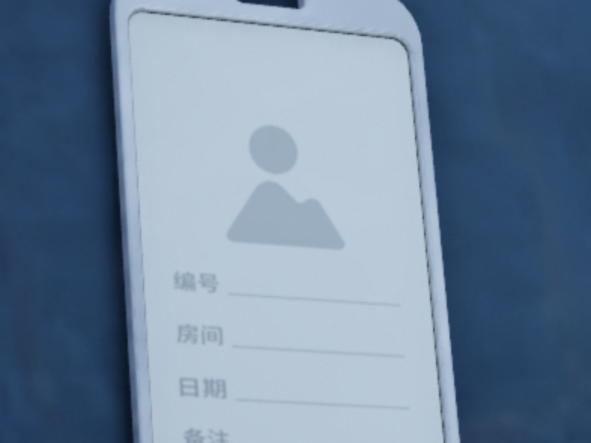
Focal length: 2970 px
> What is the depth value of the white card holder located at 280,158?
49.6 centimeters
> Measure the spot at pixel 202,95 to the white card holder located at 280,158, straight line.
1.7 centimeters
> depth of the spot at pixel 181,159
48.8 centimeters
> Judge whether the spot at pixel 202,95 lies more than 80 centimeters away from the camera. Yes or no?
no
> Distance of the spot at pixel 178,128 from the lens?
49.0 centimeters
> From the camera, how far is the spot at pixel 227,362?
47.9 centimeters
